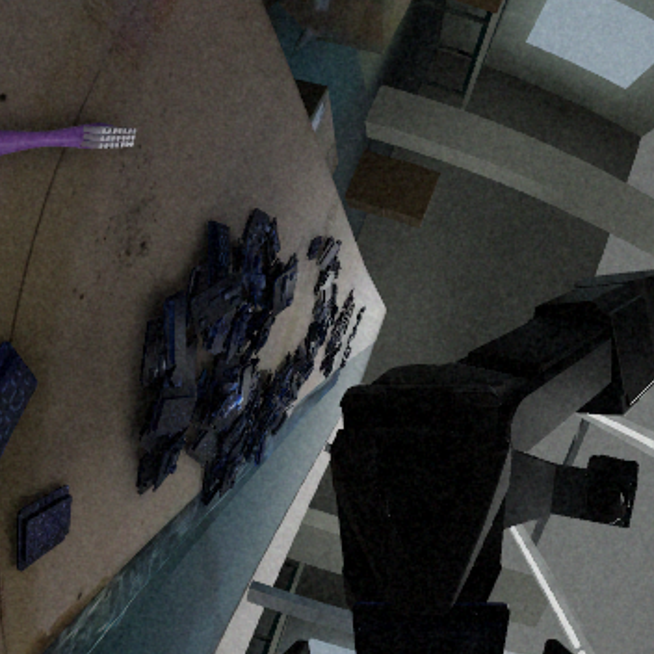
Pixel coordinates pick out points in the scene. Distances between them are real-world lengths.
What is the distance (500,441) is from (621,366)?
25.9cm

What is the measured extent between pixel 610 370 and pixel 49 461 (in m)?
0.393

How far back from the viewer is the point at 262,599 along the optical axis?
105.9 cm

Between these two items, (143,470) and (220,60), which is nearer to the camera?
(220,60)

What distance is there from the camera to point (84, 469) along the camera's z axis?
252mm

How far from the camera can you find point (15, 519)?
19.1 cm

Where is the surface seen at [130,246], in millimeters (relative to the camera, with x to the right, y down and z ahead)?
(-102, -47, 248)

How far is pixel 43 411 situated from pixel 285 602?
3.431 ft

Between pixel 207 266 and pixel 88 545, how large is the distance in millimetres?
198

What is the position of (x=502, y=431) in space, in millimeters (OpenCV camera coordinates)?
(105, 61, 280)

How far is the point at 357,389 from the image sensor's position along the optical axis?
0.661 feet

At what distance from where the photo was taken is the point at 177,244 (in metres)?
0.300

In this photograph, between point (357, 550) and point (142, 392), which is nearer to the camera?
point (357, 550)

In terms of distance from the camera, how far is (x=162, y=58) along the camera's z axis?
207 mm

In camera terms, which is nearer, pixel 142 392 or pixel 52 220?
pixel 52 220

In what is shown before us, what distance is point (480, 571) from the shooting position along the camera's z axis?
0.570 ft

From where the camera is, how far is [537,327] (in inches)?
14.72
